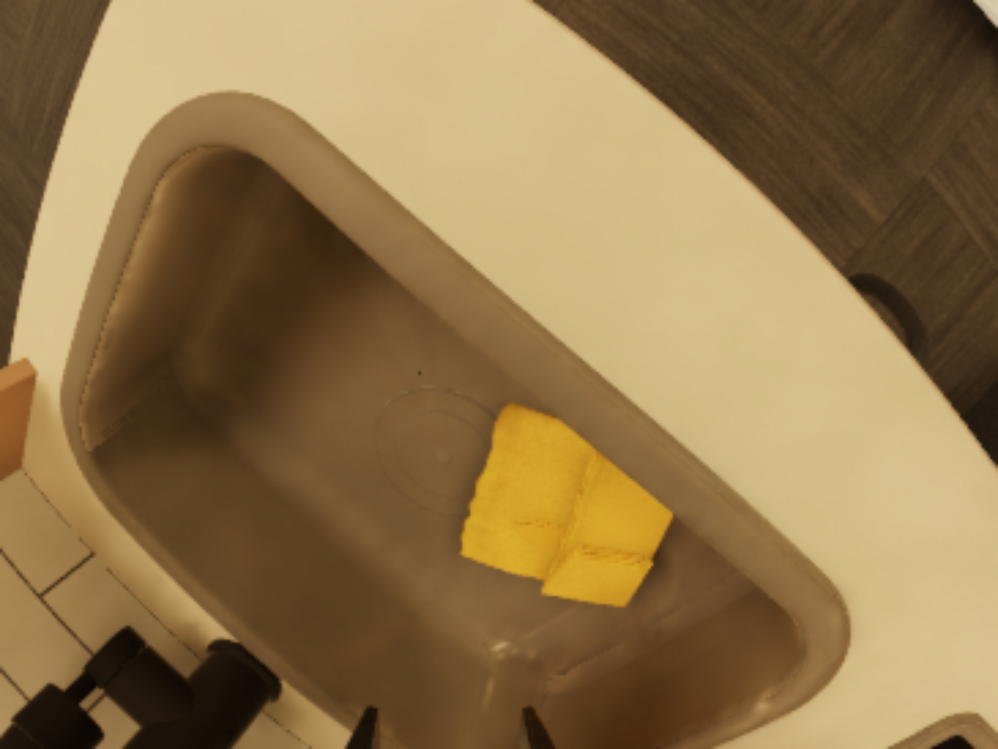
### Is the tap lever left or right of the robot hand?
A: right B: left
B

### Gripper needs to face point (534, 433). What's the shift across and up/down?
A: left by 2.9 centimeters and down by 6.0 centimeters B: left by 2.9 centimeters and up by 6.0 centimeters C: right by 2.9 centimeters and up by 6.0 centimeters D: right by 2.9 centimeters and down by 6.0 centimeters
C

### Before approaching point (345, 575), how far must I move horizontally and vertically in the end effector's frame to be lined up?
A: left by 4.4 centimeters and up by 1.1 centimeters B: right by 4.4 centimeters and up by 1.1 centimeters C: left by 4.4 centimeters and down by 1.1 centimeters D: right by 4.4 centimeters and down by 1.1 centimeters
C

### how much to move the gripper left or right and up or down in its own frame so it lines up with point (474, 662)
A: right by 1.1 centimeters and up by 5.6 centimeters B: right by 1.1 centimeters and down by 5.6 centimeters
B

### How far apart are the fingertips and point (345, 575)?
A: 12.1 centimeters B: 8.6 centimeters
A

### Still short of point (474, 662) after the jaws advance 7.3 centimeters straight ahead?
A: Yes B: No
A

